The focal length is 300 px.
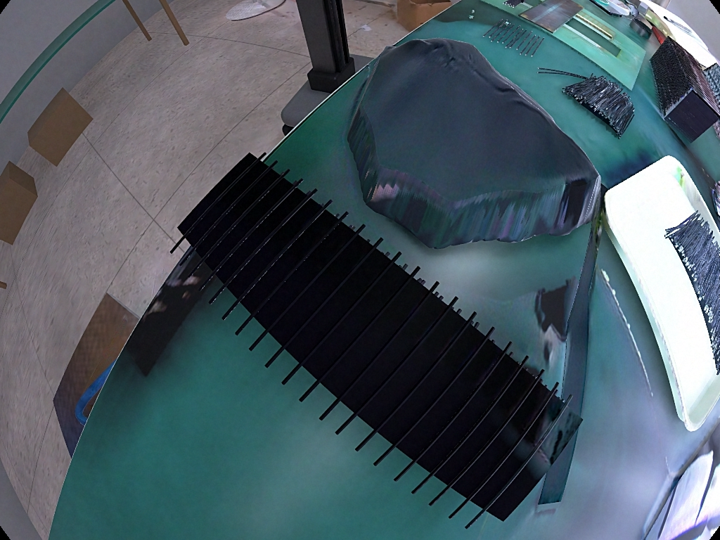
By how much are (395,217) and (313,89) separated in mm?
1054

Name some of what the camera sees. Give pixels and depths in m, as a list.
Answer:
- brown flat plate (538, 15): 0.347 m
- black bag (410, 124): 0.245 m
- green fixture board (631, 58): 0.321 m
- white tray (639, 235): 0.227 m

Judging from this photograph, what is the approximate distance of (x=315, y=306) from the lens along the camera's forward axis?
0.16 metres

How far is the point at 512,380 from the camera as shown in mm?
134

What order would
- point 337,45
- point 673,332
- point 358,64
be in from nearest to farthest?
point 673,332 < point 337,45 < point 358,64

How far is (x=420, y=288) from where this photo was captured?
0.15 m

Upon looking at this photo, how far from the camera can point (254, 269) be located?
165mm

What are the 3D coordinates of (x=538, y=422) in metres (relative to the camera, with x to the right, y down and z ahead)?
(0.095, 0.080, 0.128)

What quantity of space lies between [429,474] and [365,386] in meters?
0.06

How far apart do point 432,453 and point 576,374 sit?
6.47 inches

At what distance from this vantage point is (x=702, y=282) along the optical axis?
188mm

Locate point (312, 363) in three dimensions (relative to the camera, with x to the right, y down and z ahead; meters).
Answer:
(-0.024, 0.047, 0.148)

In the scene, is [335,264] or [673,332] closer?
[335,264]

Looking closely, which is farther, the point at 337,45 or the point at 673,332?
the point at 337,45

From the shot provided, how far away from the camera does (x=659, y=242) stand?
0.22m

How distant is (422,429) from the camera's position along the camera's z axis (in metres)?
0.13

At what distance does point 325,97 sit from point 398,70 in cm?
90.3

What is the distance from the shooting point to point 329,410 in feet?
0.46
